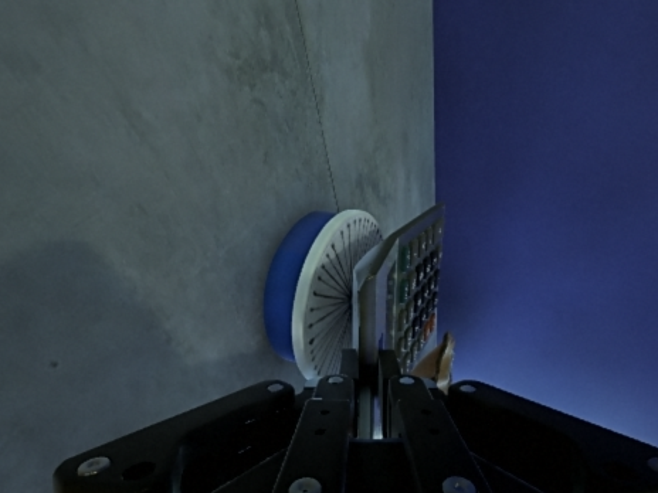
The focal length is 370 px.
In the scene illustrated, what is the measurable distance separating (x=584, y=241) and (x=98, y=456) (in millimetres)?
506

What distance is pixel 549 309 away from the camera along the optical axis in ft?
1.683

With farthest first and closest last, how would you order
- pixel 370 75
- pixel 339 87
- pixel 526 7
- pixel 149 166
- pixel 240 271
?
pixel 526 7 > pixel 370 75 > pixel 339 87 > pixel 240 271 > pixel 149 166

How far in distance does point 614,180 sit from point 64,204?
464 millimetres

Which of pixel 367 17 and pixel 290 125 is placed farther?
pixel 367 17

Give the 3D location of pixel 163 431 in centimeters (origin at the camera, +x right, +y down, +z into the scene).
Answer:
(-3.8, 4.4, 8.7)

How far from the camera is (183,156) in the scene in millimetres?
146

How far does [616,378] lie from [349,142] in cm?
58.2

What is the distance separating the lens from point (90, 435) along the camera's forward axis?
0.415ft

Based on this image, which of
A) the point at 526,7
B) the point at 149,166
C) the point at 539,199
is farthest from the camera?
the point at 539,199

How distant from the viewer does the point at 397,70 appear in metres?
0.307

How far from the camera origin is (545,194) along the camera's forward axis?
0.422 m

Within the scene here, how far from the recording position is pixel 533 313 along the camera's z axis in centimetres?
53.1

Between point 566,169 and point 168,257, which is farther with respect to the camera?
point 566,169

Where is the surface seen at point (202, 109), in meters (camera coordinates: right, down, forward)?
(-0.047, -0.050, 0.151)

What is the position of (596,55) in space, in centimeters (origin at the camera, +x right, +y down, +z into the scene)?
(24.0, -16.8, 33.1)

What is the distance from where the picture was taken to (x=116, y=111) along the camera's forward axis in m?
0.124

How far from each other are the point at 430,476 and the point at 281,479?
0.025m

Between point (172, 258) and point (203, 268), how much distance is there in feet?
0.052

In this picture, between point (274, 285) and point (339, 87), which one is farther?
point (339, 87)

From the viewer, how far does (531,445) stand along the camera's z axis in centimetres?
8.4

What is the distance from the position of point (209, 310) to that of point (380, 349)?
76mm

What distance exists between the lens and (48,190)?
11.1 cm
